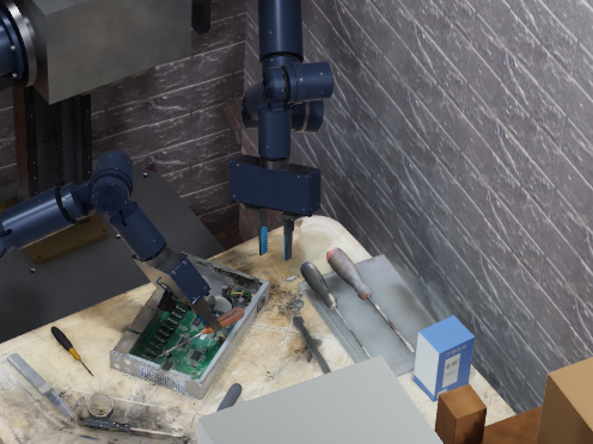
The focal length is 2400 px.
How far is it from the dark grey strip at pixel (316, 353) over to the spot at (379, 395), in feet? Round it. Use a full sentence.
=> The spot at (379, 395) lies at a distance from the dark grey strip at pixel (316, 353) of about 6 ft.
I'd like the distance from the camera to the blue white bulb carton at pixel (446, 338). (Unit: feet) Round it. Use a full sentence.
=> The photo places the blue white bulb carton at pixel (446, 338) at a depth of 14 ft.
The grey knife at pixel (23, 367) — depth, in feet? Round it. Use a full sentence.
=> The distance from the camera to the grey knife at pixel (23, 367) is 14 ft.
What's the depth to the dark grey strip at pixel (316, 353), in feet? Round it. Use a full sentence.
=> The range from the camera to the dark grey strip at pixel (316, 353) is 14 ft.
